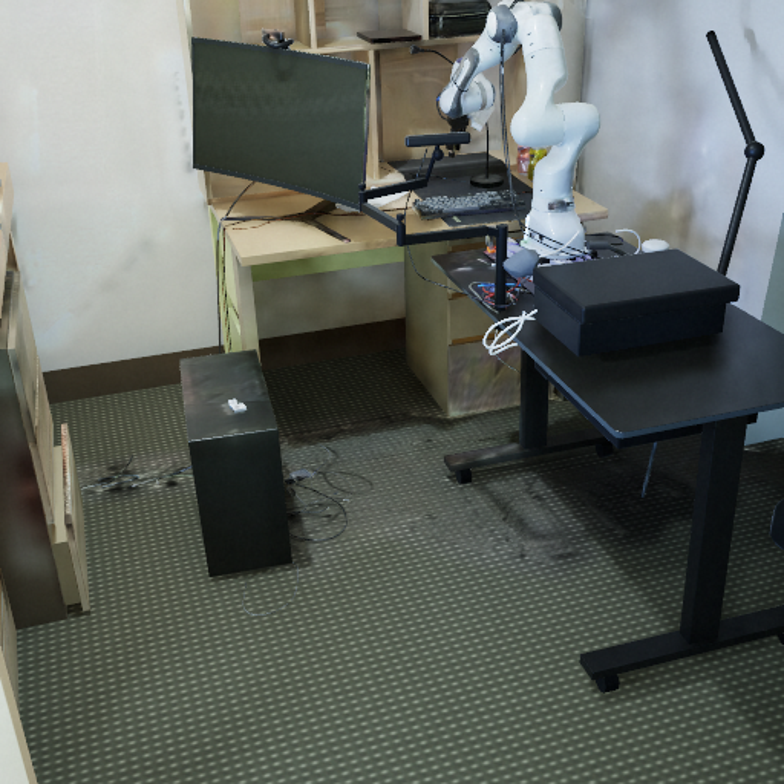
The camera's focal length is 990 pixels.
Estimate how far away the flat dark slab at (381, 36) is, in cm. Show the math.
Physical size ≈ 20.5 cm
Edges: (360, 38), (419, 34)
Size in pixels = √((419 − 360)² + (38 − 34)²) = 59 px
Distance from the camera = focal length × physical size ÷ size in pixels = 990 × 20.5 ÷ 59 = 344.0 cm
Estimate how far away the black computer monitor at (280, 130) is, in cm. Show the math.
Physical size ≈ 46.0 cm
Edges: (280, 30), (280, 186)
Size in pixels = 186 − 30 = 156 px
Distance from the camera = focal length × physical size ÷ size in pixels = 990 × 46.0 ÷ 156 = 291.9 cm
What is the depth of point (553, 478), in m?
3.239
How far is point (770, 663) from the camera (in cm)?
243.7
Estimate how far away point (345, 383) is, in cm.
392.4
